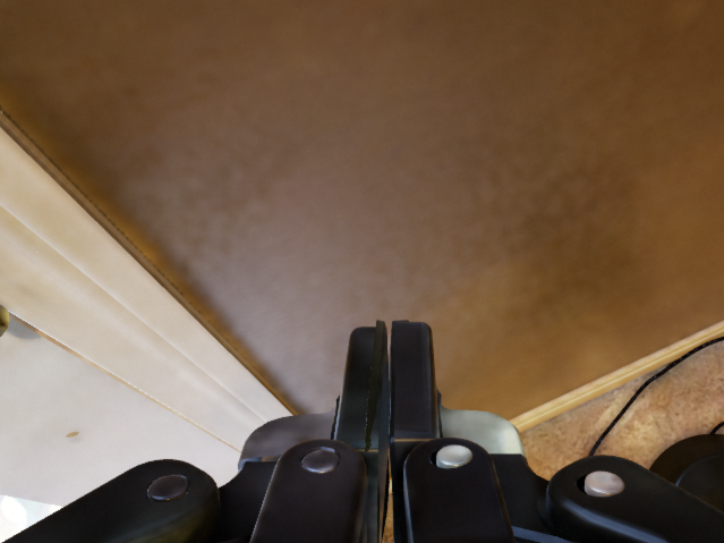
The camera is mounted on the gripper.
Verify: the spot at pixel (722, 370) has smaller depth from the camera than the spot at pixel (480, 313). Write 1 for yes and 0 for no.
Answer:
0
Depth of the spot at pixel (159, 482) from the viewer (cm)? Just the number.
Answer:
10.7
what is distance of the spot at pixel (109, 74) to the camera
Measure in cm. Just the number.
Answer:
26.6
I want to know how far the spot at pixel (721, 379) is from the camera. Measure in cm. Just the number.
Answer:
124.8
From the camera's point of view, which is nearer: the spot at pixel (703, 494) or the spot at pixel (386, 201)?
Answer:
spot at pixel (386, 201)
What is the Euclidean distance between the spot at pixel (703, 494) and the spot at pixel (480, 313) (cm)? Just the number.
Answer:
67.1
